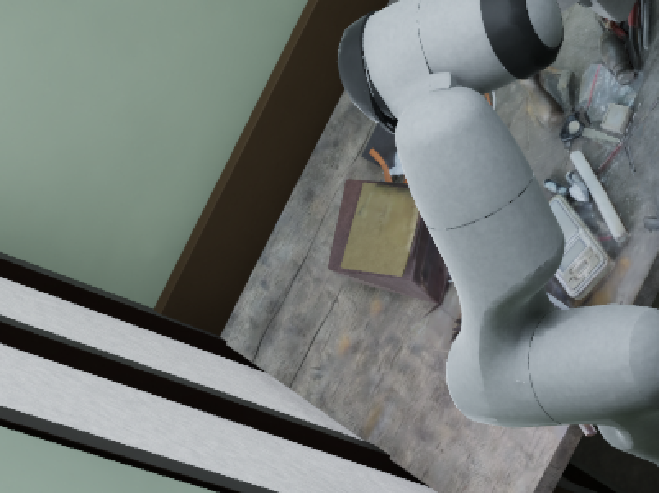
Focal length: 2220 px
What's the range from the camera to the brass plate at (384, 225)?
About 271 cm.
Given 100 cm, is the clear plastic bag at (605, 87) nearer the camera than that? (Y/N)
N.
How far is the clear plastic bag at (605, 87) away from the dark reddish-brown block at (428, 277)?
About 31 cm.
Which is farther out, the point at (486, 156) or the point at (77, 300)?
The point at (77, 300).
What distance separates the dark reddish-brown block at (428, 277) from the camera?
About 269 cm.
